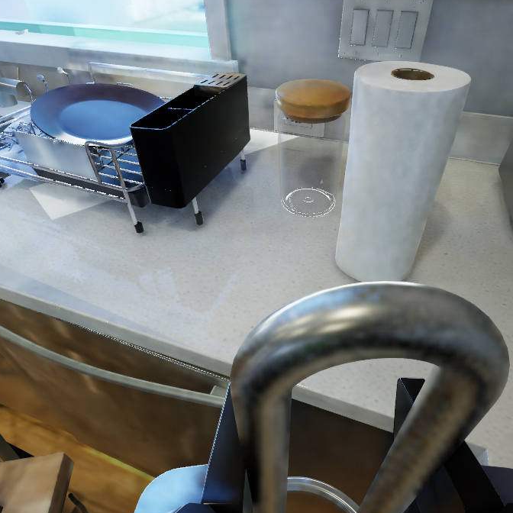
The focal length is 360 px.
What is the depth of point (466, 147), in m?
0.795
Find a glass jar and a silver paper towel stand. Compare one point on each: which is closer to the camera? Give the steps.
Glass jar: at (308, 195), depth ≈ 61.8 cm
Silver paper towel stand: at (452, 394), depth ≈ 4.9 cm
Depths: 4.9 < 61.8
Closer to the camera: silver paper towel stand
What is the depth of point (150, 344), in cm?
47.7
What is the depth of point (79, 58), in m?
0.971
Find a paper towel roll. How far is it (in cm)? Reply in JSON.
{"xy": [388, 98], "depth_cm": 35.6}
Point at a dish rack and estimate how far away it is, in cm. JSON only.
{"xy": [61, 158], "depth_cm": 57.6}
